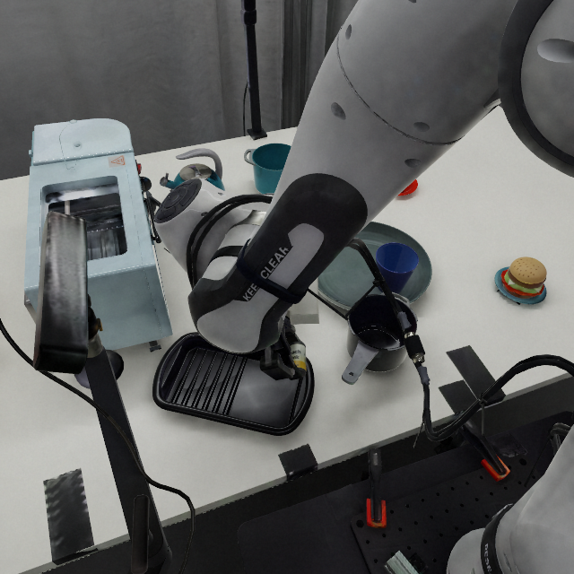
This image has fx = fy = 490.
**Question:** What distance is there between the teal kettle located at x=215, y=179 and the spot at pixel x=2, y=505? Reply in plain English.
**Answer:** The 3D distance between the teal kettle located at x=215, y=179 and the spot at pixel x=2, y=505 comes to 726 mm.

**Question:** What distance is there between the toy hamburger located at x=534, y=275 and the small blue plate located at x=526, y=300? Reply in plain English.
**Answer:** The 3D distance between the toy hamburger located at x=534, y=275 and the small blue plate located at x=526, y=300 comes to 56 mm.

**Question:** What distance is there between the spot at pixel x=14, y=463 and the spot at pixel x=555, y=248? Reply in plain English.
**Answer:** The 3D distance between the spot at pixel x=14, y=463 and the spot at pixel x=555, y=248 comes to 1092 mm.

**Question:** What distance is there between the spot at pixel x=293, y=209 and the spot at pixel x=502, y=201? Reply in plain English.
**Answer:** The 3D distance between the spot at pixel x=293, y=209 and the spot at pixel x=502, y=201 comes to 980 mm.

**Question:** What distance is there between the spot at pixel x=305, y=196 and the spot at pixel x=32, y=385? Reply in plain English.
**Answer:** The 3D distance between the spot at pixel x=305, y=196 and the spot at pixel x=32, y=385 comes to 678 mm.

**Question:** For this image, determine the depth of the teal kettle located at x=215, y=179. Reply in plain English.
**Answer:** The teal kettle located at x=215, y=179 is at a depth of 1102 mm.

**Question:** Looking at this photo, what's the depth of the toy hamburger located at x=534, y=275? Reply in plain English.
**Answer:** The toy hamburger located at x=534, y=275 sits 916 mm from the camera.

